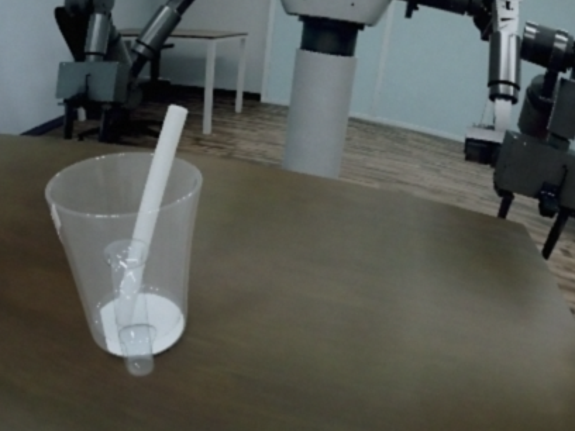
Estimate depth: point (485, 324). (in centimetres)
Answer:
Roughly 29.6 cm.
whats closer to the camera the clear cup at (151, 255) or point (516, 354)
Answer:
The clear cup at (151, 255).
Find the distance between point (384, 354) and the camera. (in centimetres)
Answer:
Roughly 25.8 cm.
